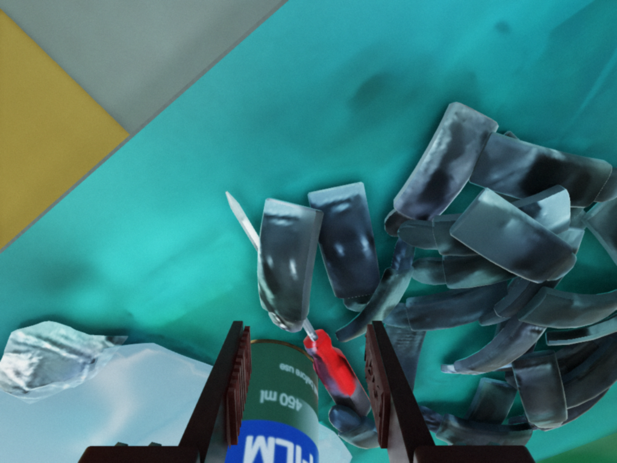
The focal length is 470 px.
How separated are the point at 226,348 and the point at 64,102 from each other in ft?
2.876

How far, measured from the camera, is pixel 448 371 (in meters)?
0.289

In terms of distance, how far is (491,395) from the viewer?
1.003 ft

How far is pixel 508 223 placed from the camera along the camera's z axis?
0.651 ft

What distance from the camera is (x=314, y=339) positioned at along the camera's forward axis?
27.8 cm

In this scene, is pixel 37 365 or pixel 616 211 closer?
pixel 616 211

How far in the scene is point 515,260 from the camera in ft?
0.679

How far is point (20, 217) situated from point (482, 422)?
639mm

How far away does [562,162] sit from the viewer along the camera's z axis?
0.203m

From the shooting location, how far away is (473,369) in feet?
0.894

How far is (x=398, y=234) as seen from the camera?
23.8cm

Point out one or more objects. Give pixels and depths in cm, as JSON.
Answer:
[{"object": "red handled screwdriver", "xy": [328, 362], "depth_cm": 28.1}, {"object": "grey headphone component", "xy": [276, 254], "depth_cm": 23.4}]

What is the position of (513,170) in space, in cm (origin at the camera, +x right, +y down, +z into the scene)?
(9.2, -2.7, 20.8)

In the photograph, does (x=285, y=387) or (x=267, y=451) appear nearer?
(x=267, y=451)

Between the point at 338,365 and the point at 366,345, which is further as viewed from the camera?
the point at 338,365

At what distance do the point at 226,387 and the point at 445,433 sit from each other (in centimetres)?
22.5

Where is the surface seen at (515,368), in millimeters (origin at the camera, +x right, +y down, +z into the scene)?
(124, 82, 279)

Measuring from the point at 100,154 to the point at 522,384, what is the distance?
32.53 inches
